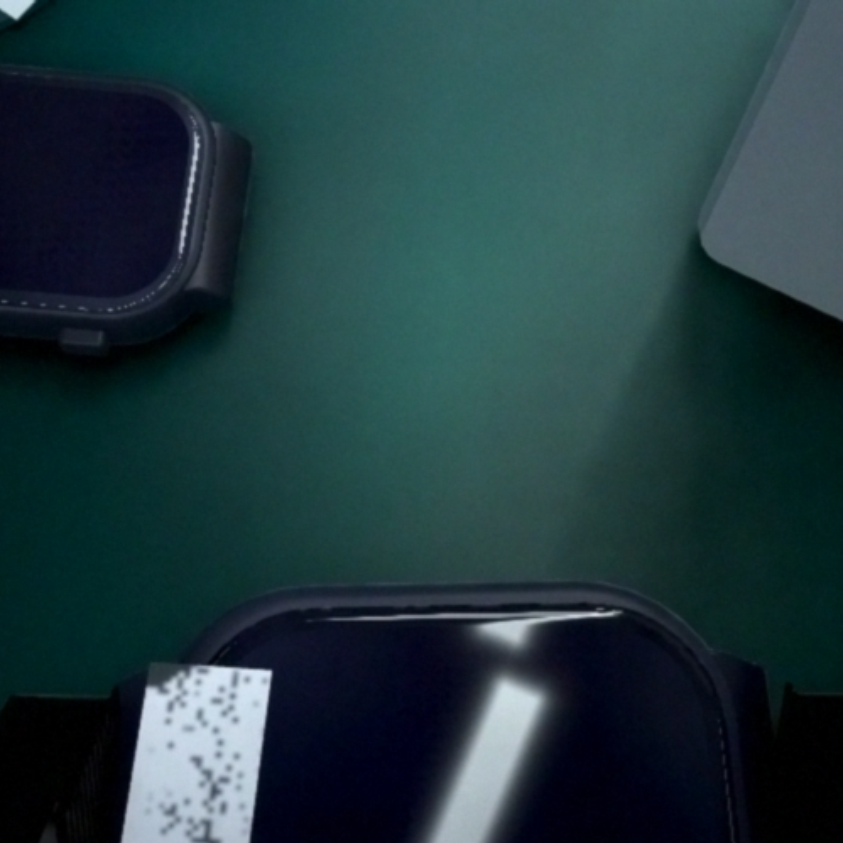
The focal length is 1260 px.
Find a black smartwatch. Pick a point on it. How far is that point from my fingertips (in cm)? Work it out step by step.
Where the fingertips would meet: at (448, 765), depth ~ 10.7 cm
Black smartwatch: at (147, 228), depth ~ 17.7 cm
Forward = object depth - fingertip depth = 17.7 - 10.7 = 7.0 cm
Right of the fingertips ~ -4.0 cm
Down from the fingertips ~ -6.3 cm
Straight-line distance = sqrt(forward**2 + right**2 + down**2) = sqrt(7.0**2 + (-4.0)**2 + (-6.3)**2) = 10.2 cm
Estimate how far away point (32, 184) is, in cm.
17.8
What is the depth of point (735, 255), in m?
0.183
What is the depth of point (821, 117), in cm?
15.0
